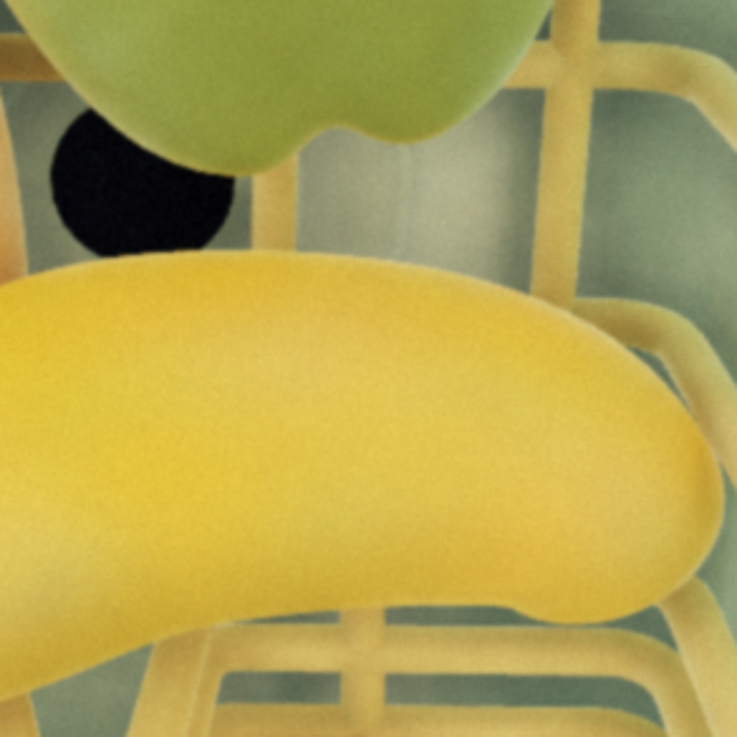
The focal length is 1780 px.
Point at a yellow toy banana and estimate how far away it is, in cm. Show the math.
Position in the image: (511, 453)
Edge pixels: (137, 255), (193, 630)
Apparent size = sqrt((193 - 137)**2 + (630 - 255)**2) = 379 px
Actual size ~ 2.7 cm
Depth = focal length * actual size / apparent size = 1780 * 2.7 / 379 = 12.7 cm
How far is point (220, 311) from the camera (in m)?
0.126
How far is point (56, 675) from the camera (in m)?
0.125
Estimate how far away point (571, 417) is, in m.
0.133
